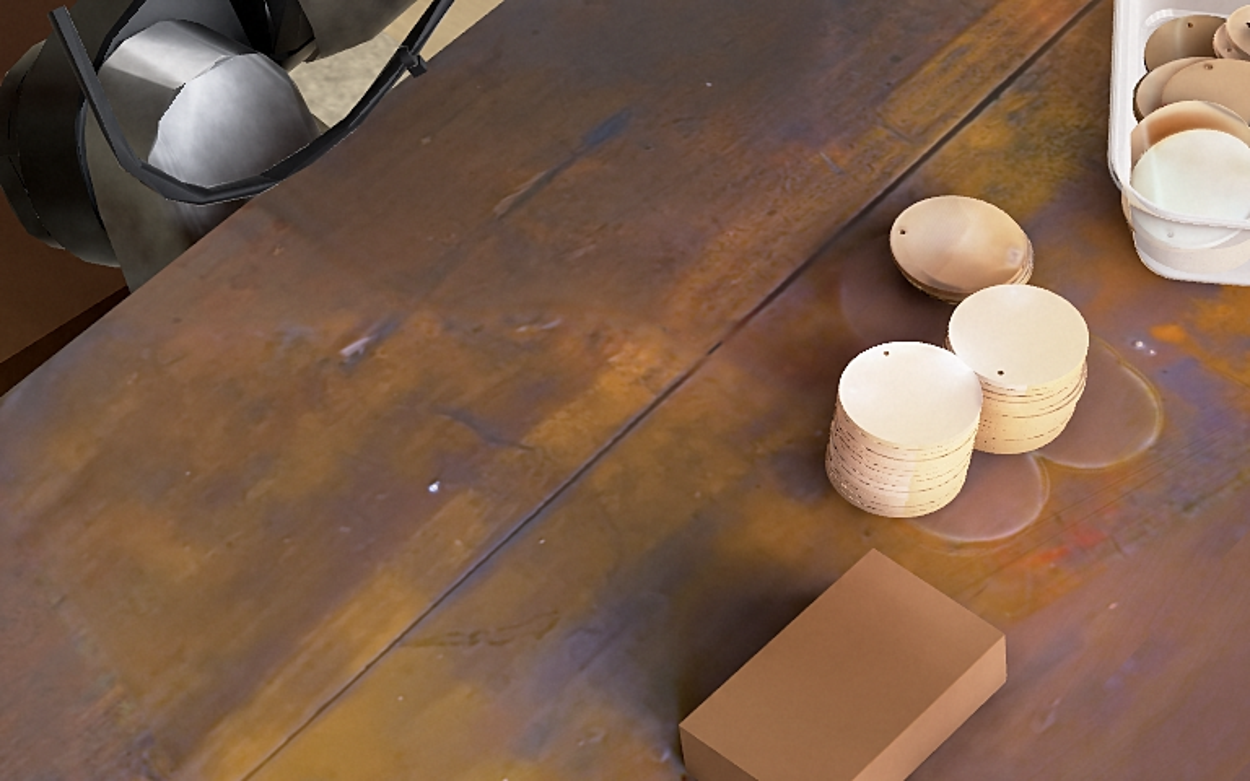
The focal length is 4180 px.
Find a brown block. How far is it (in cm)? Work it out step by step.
Location: (856, 646)
Opposite edges: (780, 631), (910, 774)
Size in the image = sqrt((910 - 780)**2 + (774 - 631)**2) = 193 px
Physical size ~ 6.2 cm
Distance from the camera = focal length * physical size / size in the image = 4180 * 6.2 / 193 = 134.3 cm
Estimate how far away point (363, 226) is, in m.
1.51
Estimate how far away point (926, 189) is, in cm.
153.6
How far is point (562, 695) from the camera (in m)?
1.37
